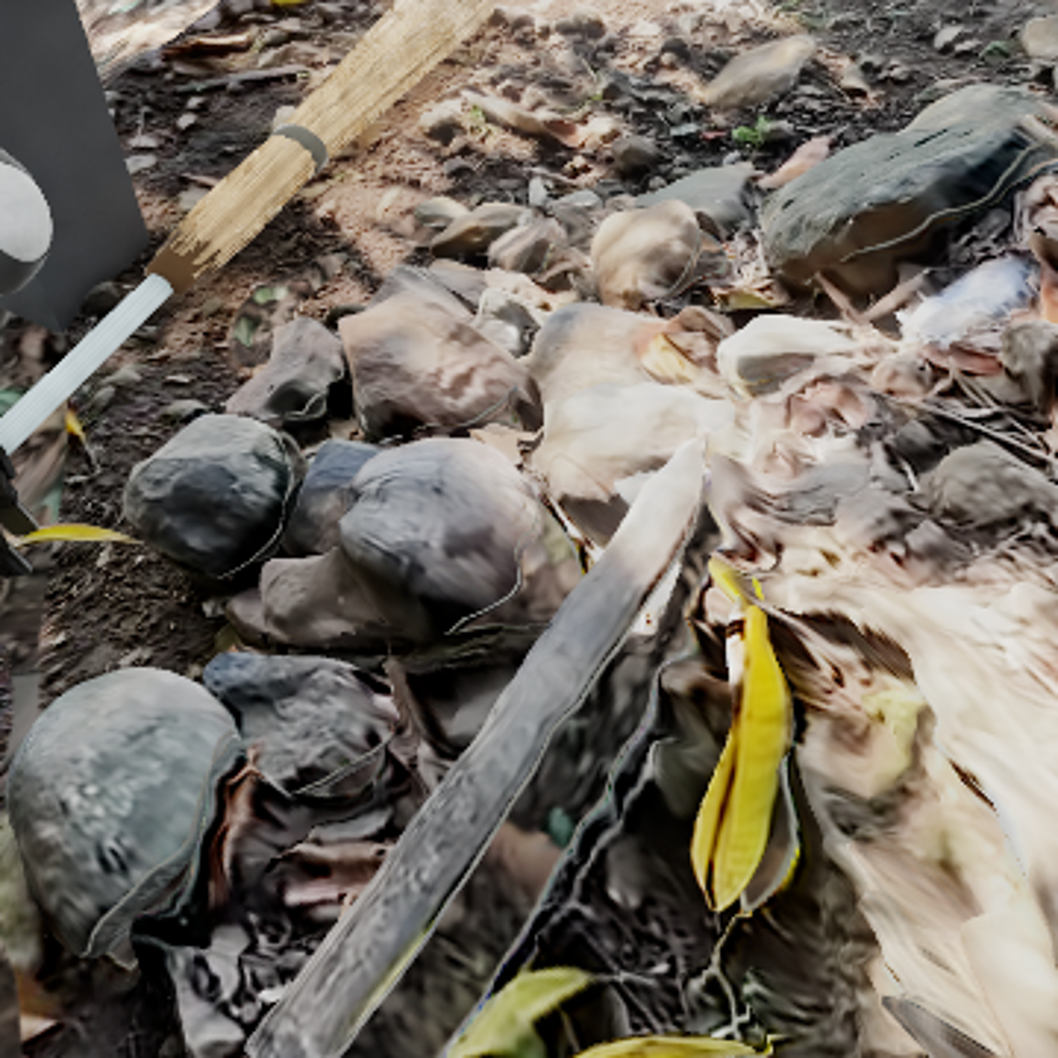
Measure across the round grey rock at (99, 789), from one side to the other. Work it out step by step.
Real size ≈ 13.1 cm
Edges: (29, 731), (187, 862)
Size in the image = √((187 - 29)² + (862 - 731)²) = 205 px
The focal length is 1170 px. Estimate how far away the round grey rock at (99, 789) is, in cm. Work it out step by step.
Distance from the camera = focal length · real size / size in the image = 1170 · 13.1 / 205 = 74.8 cm
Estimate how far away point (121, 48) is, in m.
1.450
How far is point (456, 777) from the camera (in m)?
0.705
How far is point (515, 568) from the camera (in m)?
0.828
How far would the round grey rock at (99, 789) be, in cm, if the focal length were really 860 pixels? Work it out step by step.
Distance from the camera = focal length · real size / size in the image = 860 · 13.1 / 205 = 55.0 cm
